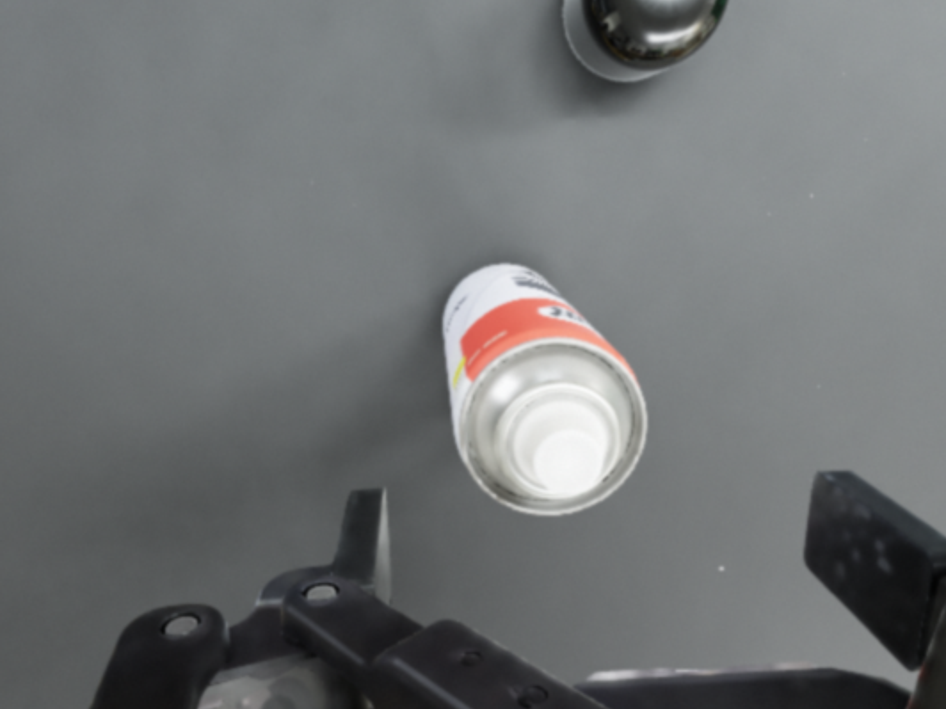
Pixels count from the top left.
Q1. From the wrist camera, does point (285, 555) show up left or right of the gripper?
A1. left

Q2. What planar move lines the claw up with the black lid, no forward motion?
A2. right 4.9 cm and up 12.0 cm

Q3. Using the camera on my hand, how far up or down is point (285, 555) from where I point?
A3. down 11.4 cm

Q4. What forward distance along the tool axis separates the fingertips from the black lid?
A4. around 12.6 cm

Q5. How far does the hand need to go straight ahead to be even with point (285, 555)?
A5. around 18.0 cm

